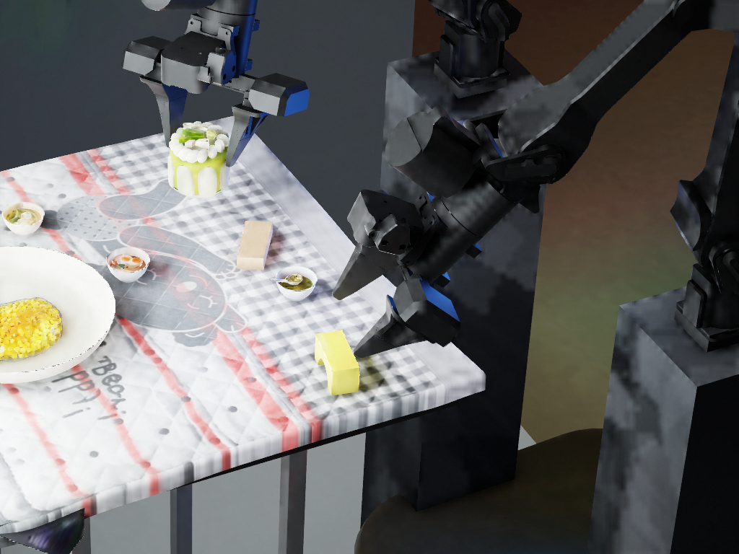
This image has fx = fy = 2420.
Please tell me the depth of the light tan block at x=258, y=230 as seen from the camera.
~2.44 metres.
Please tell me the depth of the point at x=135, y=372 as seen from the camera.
~2.28 metres.
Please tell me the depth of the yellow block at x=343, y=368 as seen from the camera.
~2.25 metres.
